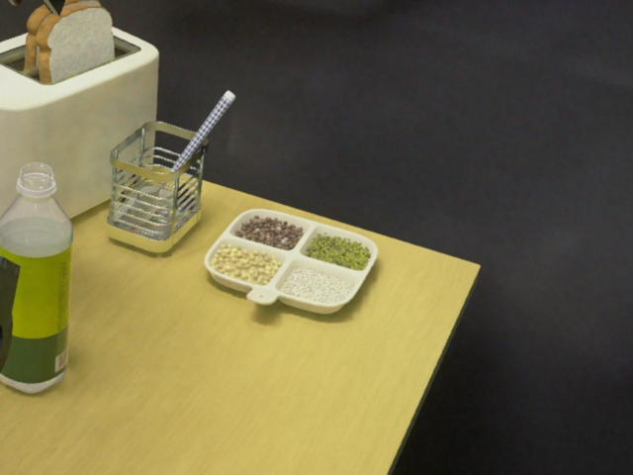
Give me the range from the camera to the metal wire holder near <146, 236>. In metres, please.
1.34 meters

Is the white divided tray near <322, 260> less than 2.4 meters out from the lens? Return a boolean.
true

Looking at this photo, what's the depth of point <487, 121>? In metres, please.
1.42 meters

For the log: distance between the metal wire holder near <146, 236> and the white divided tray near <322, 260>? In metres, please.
0.19 meters

